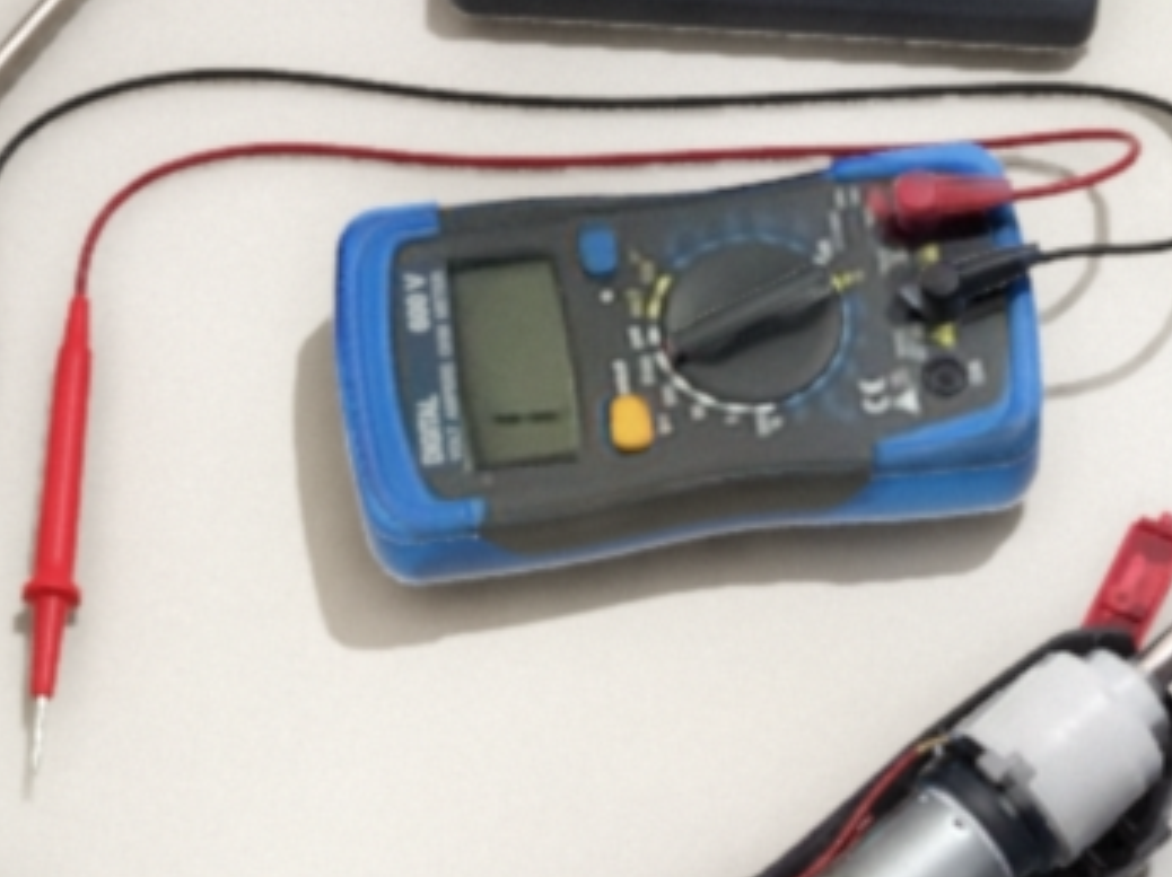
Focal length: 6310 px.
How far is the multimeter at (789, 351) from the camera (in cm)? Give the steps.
Physical size ≈ 14.7 cm
Endpoints: (339, 402), (1039, 324)
Apparent size = √((1039 − 339)² + (402 − 324)²) = 704 px
Depth = focal length × physical size / apparent size = 6310 × 14.7 / 704 = 131.8 cm
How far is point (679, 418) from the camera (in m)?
1.31
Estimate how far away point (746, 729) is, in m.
1.32
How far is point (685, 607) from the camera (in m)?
1.33
